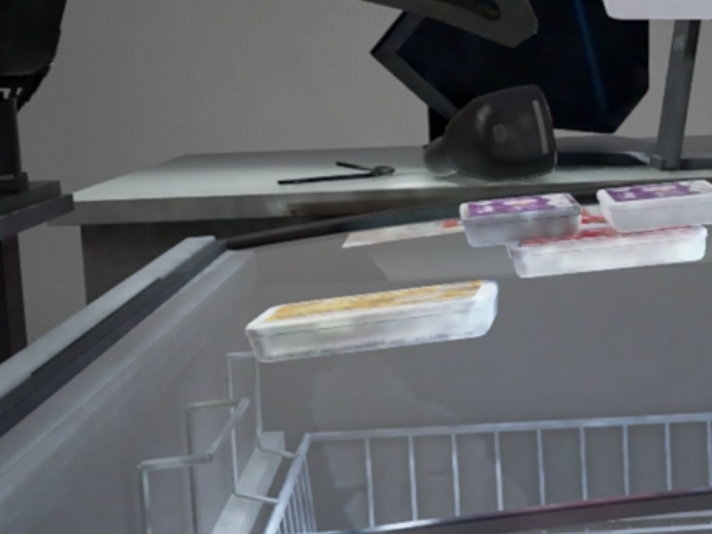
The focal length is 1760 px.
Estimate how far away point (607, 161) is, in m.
1.446
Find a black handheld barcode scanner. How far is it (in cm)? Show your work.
Position in the image: (501, 138)
Edge pixels: (478, 97), (495, 181)
Apparent span = sqrt((495 - 478)^2 + (181 - 97)^2) = 86 px
Physical span ≈ 6.4 cm
Depth = focal length * physical span / apparent span = 1760 * 6.4 / 86 = 131.0 cm
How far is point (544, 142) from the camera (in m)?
1.319
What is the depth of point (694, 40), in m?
1.364
